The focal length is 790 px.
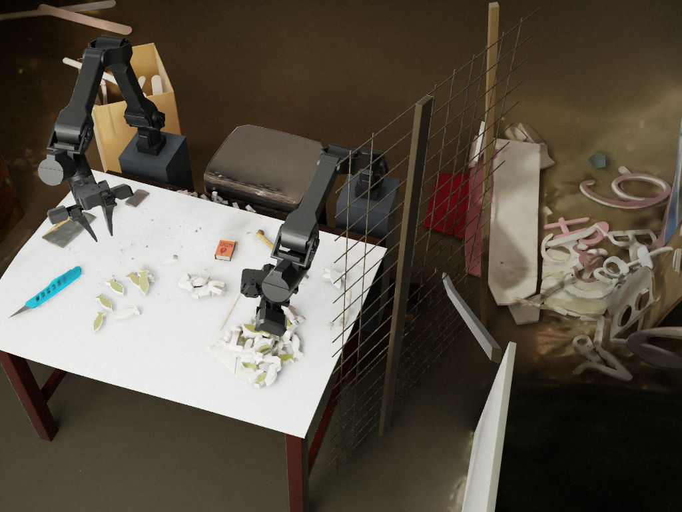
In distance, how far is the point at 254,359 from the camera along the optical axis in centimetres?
168.7

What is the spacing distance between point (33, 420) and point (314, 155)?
103.0 centimetres

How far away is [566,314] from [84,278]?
142.9 centimetres

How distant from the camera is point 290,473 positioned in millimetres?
1814

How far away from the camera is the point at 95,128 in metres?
2.519

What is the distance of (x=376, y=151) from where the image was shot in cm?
195.3

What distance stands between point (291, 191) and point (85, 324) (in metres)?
0.644

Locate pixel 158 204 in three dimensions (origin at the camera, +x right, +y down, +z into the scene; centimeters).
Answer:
(-47.0, -13.3, 202.9)

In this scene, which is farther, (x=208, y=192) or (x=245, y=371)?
(x=208, y=192)

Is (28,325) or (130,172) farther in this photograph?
(130,172)

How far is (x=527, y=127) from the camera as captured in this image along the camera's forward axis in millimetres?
3098

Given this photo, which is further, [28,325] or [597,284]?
[597,284]

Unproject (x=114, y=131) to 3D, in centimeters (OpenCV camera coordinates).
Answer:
(-72.1, -39.8, 250.6)

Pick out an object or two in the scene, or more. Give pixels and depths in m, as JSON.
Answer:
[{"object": "blue utility knife", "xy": [63, 280], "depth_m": 1.836}]

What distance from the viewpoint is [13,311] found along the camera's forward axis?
1.785m

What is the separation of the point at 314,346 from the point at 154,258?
1.540 ft

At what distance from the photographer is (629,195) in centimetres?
283.5

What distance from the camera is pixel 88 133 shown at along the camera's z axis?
1.701 m
